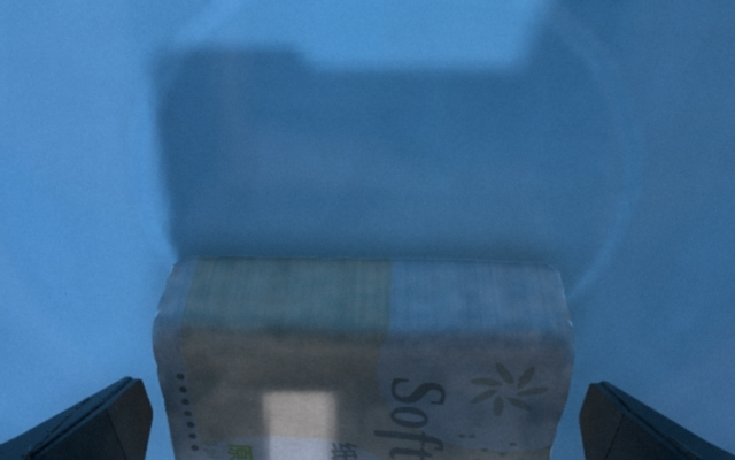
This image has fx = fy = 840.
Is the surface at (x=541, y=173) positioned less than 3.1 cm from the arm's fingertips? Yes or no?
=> no
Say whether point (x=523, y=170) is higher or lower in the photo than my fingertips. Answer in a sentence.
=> Point (x=523, y=170) is higher in the photo.
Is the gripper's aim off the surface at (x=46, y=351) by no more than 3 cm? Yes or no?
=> no
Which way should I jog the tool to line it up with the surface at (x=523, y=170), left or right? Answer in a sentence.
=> The surface at (x=523, y=170) is positioned to the gripper's right.
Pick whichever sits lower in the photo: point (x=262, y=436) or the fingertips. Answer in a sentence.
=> Point (x=262, y=436) is lower in the photo.
